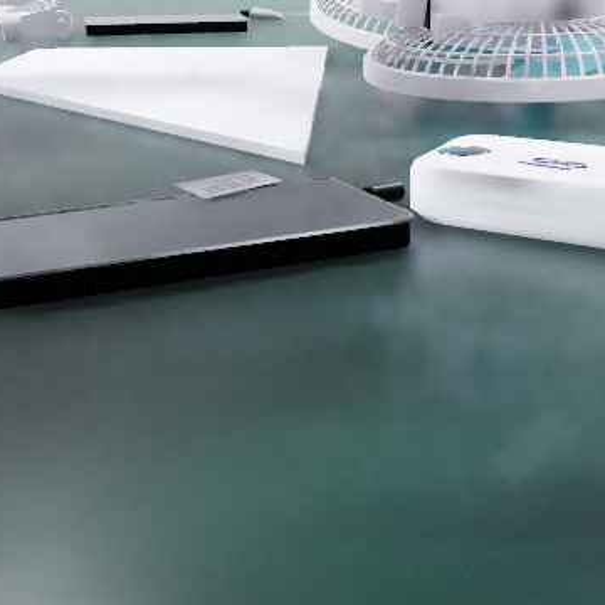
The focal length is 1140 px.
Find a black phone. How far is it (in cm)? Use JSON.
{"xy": [93, 252], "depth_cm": 37.3}
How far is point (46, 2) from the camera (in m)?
1.166
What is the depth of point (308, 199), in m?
0.436
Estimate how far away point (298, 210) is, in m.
0.420
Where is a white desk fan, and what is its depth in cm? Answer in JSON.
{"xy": [553, 46], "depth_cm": 70.9}
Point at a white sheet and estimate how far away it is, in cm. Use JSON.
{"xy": [195, 101], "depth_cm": 69.0}
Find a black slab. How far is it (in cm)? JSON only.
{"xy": [229, 24], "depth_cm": 113.1}
